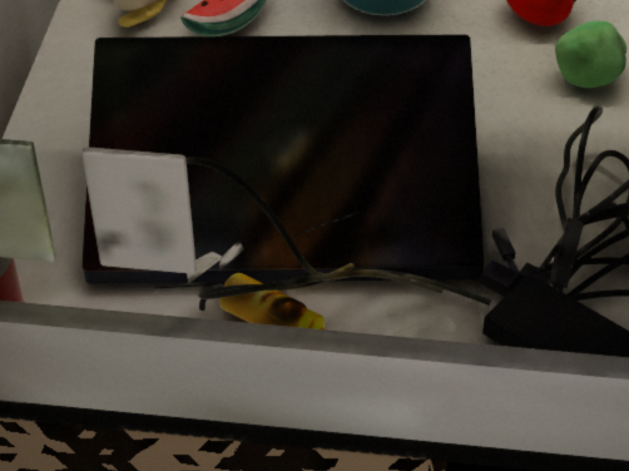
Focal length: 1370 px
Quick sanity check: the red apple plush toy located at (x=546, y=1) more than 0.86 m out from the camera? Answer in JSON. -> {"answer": true}
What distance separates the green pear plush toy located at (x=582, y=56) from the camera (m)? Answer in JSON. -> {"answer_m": 1.36}
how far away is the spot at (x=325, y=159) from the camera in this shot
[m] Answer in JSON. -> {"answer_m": 1.23}
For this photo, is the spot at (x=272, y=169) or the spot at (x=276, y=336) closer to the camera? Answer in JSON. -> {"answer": "spot at (x=276, y=336)"}
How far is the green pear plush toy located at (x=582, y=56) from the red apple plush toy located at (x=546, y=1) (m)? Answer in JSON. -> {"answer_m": 0.09}
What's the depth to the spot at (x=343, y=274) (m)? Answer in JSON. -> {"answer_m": 1.15}
